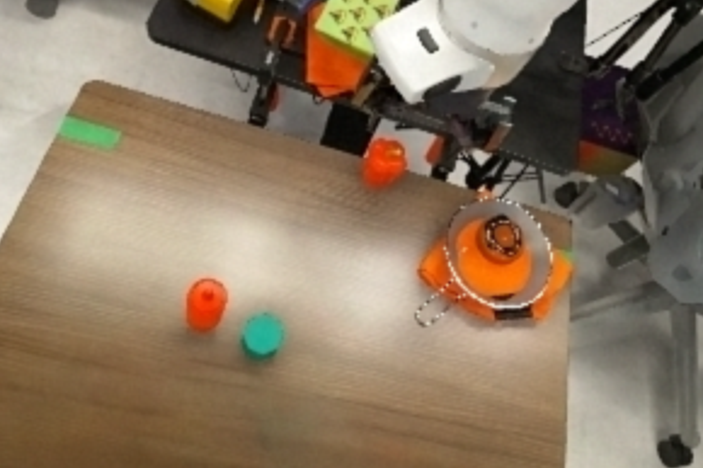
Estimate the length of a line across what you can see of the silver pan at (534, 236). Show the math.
True size ≈ 12.3 cm
Edge pixels: (446, 256), (542, 292)
Apparent size = sqrt((542 - 446)^2 + (292 - 256)^2) = 103 px
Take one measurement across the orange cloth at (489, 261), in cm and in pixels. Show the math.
True size ≈ 9.5 cm
Edge pixels: (456, 243), (525, 281)
Apparent size = sqrt((525 - 456)^2 + (281 - 243)^2) = 79 px
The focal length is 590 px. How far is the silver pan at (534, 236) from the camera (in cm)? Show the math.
Distance = focal length * true size / apparent size = 590 * 12.3 / 103 = 70.5 cm
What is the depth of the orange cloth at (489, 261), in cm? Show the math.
Distance = focal length * true size / apparent size = 590 * 9.5 / 79 = 70.9 cm
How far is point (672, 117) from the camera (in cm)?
100.9
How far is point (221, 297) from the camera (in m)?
0.532
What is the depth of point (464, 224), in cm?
71.8
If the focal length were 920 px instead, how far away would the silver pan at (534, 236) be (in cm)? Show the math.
Distance = focal length * true size / apparent size = 920 * 12.3 / 103 = 109.9 cm
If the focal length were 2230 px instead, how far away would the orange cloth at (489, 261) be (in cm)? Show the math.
Distance = focal length * true size / apparent size = 2230 * 9.5 / 79 = 268.2 cm
